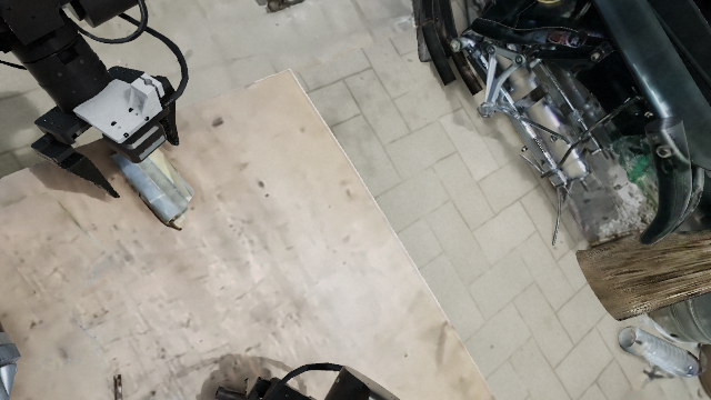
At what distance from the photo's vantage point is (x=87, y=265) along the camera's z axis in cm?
51.1

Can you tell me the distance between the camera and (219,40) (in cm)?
117.5

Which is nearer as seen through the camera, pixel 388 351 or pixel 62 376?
pixel 62 376

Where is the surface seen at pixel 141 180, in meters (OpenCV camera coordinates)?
(-0.247, -0.022, 0.539)

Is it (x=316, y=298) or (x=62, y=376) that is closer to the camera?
(x=62, y=376)

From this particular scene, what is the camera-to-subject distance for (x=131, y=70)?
1.591 feet

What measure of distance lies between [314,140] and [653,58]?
2.612ft

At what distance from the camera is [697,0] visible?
51.17 inches

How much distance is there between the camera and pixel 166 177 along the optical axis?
0.567 metres

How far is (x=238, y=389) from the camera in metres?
0.536

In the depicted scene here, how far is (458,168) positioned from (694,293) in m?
0.700

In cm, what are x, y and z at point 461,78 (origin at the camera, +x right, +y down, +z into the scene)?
(33.3, -38.2, 146.2)

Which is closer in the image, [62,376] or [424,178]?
[62,376]

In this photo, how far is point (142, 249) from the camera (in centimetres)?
53.7

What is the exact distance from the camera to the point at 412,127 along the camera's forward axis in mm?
1336

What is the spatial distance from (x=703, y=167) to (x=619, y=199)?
1.874 feet

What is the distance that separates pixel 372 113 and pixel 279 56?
0.961 ft
